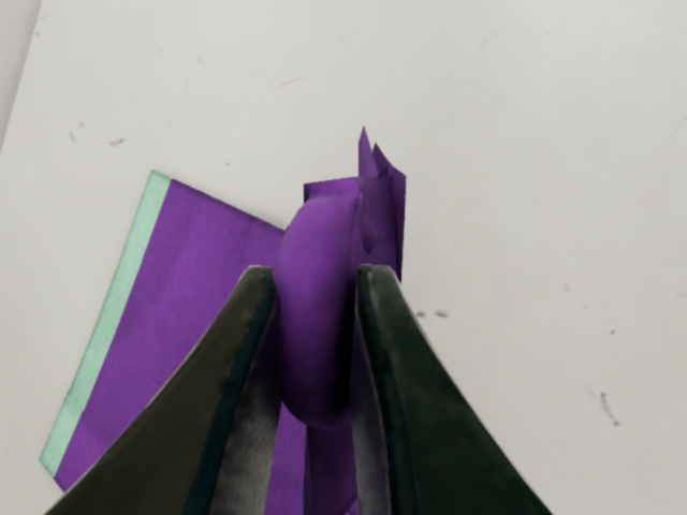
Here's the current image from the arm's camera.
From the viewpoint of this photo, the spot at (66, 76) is 47.0 cm away.
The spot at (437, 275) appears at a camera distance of 27.5 cm.
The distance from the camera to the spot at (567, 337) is 24.1 cm.
